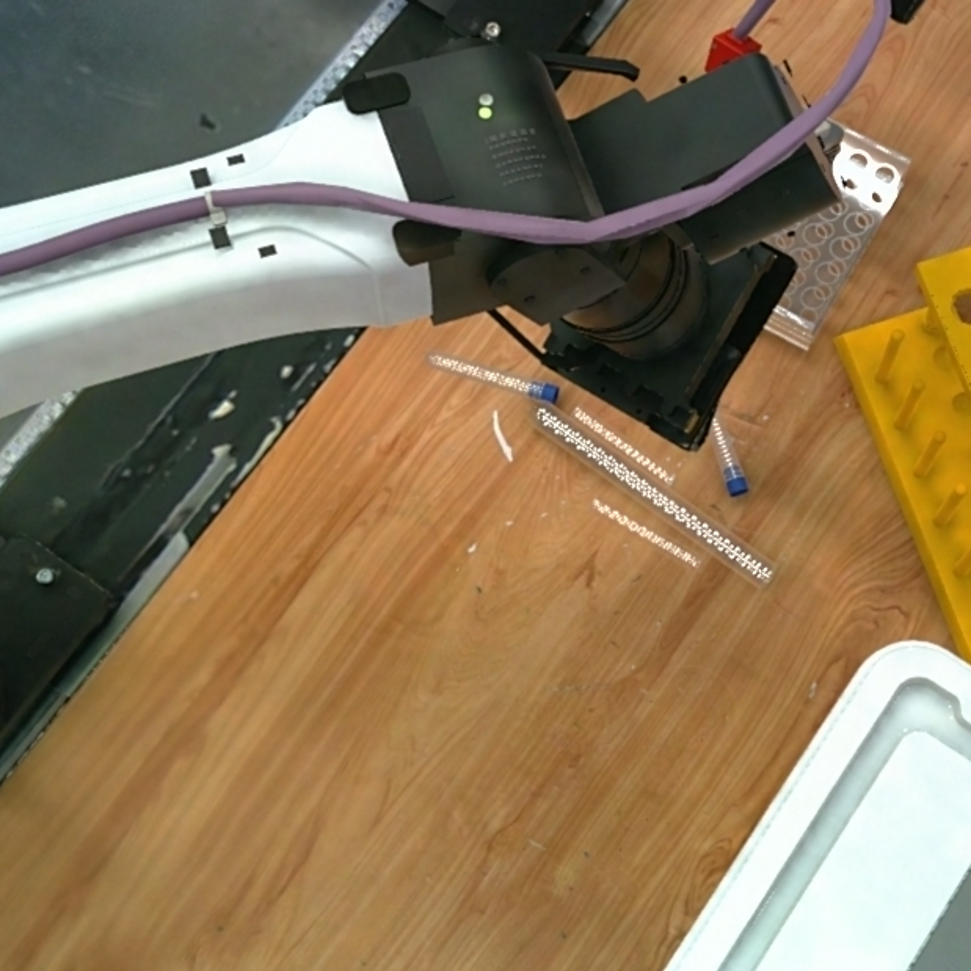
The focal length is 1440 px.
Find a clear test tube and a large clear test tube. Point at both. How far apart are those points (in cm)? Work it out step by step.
Clear test tube: pixel (505, 383), depth ~ 88.0 cm
Large clear test tube: pixel (672, 501), depth ~ 85.4 cm
Difference across the image ~ 12.5 cm
Depth difference = 88.0 - 85.4 = 2.6 cm
Total distance = sqrt(difference across the image**2 + depth difference**2) = sqrt(12.5**2 + 2.6**2) = 12.8 cm
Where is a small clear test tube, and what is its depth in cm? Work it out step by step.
Pixel: (604, 513)
Edges: (592, 502), (704, 567)
Apparent size = sqrt((704 - 592)**2 + (567 - 502)**2) = 129 px
Physical size ~ 7.8 cm
Depth = focal length * physical size / apparent size = 1440 * 7.8 / 129 = 87.1 cm
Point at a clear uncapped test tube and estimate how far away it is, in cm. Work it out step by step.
Pixel: (621, 444)
Edges: (574, 409), (677, 483)
Apparent size = sqrt((677 - 574)**2 + (483 - 409)**2) = 127 px
Physical size ~ 7.8 cm
Depth = focal length * physical size / apparent size = 1440 * 7.8 / 127 = 88.4 cm
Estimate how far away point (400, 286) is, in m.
0.465
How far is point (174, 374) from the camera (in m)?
0.889
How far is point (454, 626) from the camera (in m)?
0.851
